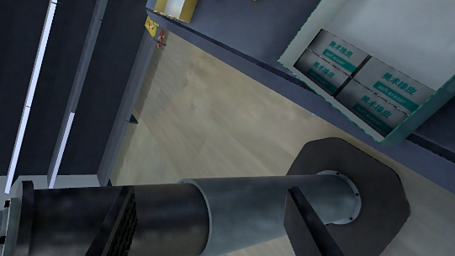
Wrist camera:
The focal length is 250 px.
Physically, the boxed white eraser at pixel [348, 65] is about 5.2 cm in length.
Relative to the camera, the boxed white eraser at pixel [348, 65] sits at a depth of 21.2 cm.
